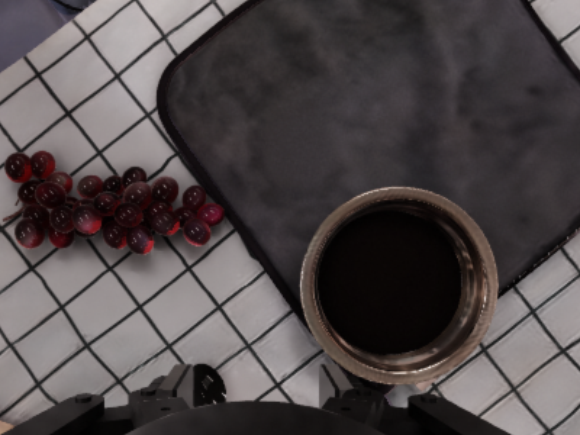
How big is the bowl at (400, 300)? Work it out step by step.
Physical size ≈ 13.4 cm
Opposite edges: (300, 285), (498, 285)
Size in pixels = 498 − 300 = 198 px
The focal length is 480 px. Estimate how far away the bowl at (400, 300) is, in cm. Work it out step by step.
Depth = focal length × physical size ÷ size in pixels = 480 × 13.4 ÷ 198 = 32.5 cm
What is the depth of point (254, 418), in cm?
6.0
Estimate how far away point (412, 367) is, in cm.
32.7
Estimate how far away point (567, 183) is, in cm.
36.2
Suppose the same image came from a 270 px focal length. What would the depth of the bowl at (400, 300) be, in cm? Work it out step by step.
Depth = focal length × physical size ÷ size in pixels = 270 × 13.4 ÷ 198 = 18.3 cm
